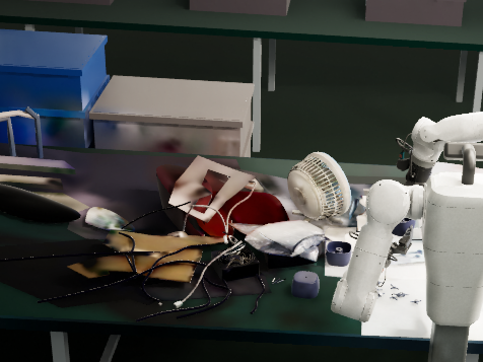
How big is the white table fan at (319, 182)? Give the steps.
True size ≈ 24.1 cm
Edges: (319, 152), (319, 220)
Apparent size = 220 − 152 = 68 px
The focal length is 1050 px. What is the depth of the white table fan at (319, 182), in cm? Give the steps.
Distance = focal length × true size / apparent size = 1050 × 24.1 / 68 = 372.1 cm
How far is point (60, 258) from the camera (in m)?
3.476
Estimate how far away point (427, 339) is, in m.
3.193
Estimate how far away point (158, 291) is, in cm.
333.1
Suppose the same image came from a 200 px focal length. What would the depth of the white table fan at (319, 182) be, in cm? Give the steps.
Distance = focal length × true size / apparent size = 200 × 24.1 / 68 = 70.9 cm
